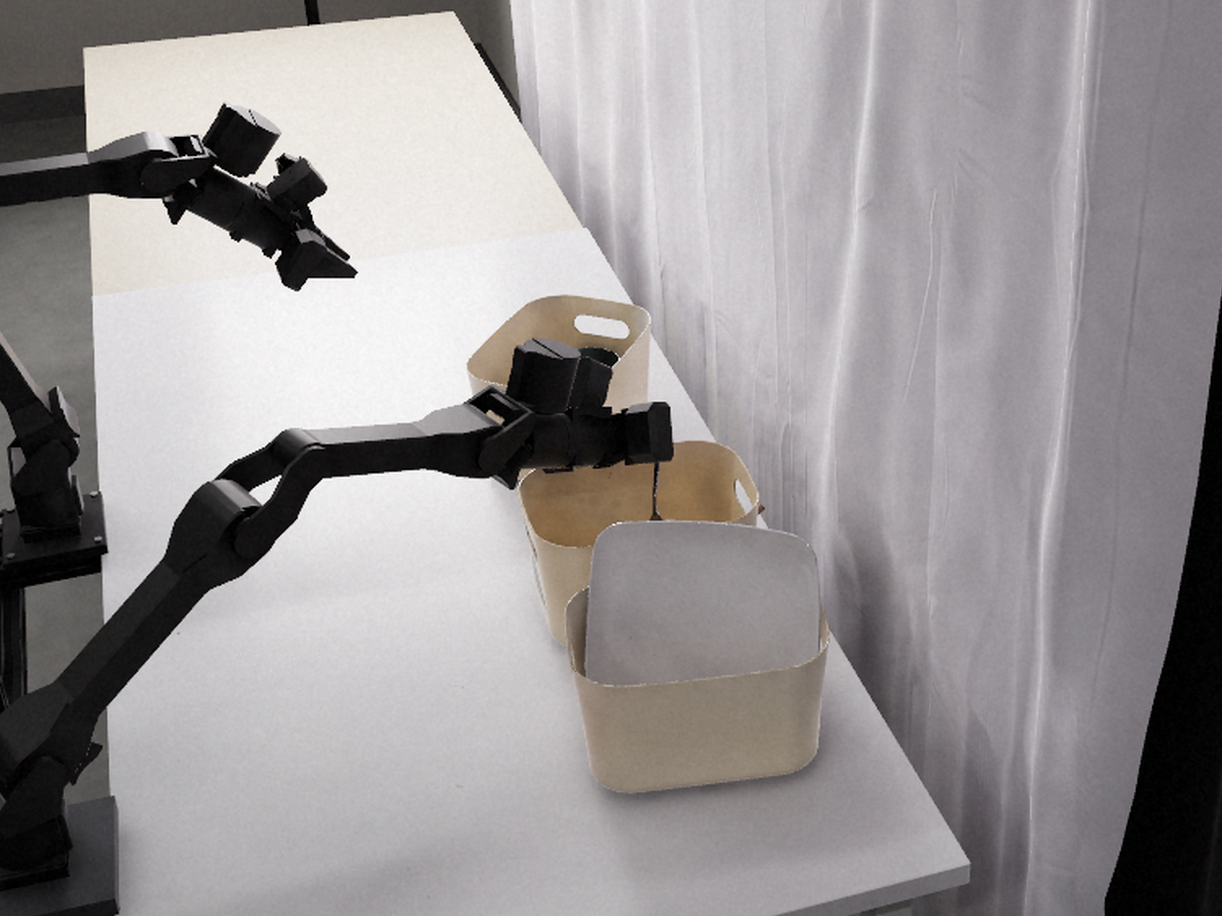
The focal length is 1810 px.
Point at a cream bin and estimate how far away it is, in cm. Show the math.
Position in the image: (757, 736)
Endpoints: (574, 687), (821, 702)
Apparent size = √((821 − 574)² + (702 − 687)²) = 247 px
True size ≈ 23.9 cm
Distance = focal length × true size / apparent size = 1810 × 23.9 / 247 = 175.1 cm
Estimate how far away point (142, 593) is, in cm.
160.5
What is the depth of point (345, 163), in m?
3.143
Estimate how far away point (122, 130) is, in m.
3.264
